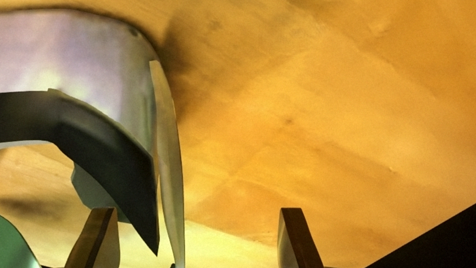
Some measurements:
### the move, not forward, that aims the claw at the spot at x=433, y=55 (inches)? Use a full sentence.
Relative to where the gripper currently aims, the spot at x=433, y=55 lies 6.2 inches to the right and 0.6 inches up.

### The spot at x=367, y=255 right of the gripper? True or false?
true

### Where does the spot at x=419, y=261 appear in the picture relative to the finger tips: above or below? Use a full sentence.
In the picture, the spot at x=419, y=261 is below the finger tips.

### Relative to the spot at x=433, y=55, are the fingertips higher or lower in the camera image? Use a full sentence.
In the camera image, the fingertips appear lower than the spot at x=433, y=55.

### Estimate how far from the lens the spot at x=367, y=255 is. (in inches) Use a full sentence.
The range from the camera to the spot at x=367, y=255 is 19.0 inches.

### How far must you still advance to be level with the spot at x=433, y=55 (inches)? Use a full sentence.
Ignoring sideways offset, the spot at x=433, y=55 is ahead of the fingertips along the gripper's pointing direction by 6.7 inches.

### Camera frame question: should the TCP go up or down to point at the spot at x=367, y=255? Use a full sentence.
The gripper, to aim squarely at the spot at x=367, y=255, must move in the image down.

